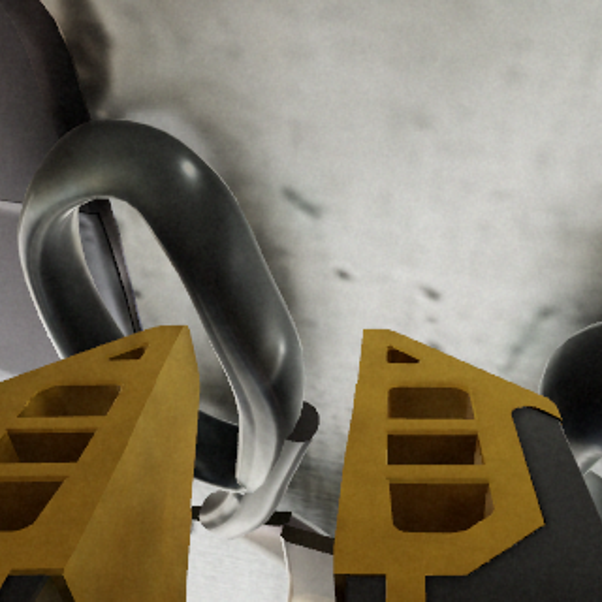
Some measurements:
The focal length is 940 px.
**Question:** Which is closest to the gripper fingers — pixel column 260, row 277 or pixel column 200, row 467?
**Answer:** pixel column 260, row 277

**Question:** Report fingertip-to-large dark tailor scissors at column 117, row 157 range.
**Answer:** 3.9 cm

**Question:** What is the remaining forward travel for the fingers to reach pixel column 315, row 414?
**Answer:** 1.8 cm

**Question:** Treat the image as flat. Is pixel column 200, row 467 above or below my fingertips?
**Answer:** below

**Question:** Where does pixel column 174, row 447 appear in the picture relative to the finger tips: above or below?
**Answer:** below

